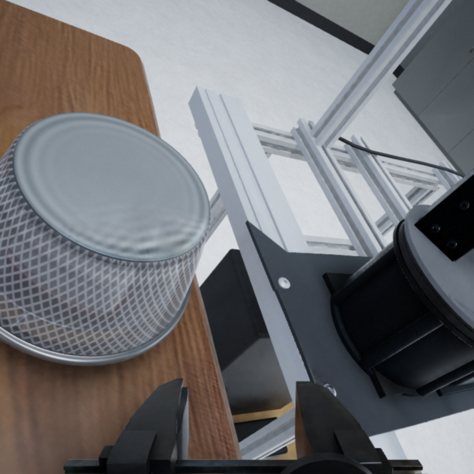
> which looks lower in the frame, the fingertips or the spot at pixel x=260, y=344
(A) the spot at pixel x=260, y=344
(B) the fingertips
B
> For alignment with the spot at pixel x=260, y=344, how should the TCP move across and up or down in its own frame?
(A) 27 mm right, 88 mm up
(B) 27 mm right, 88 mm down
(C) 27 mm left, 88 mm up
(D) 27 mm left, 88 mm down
B
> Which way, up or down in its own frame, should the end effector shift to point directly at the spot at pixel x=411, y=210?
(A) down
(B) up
B
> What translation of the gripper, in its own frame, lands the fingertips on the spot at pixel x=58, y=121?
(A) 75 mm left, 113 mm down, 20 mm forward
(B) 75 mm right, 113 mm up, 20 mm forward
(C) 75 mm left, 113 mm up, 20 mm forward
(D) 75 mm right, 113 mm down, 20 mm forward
C
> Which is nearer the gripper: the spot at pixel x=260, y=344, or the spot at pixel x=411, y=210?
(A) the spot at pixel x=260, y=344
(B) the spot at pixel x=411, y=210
B
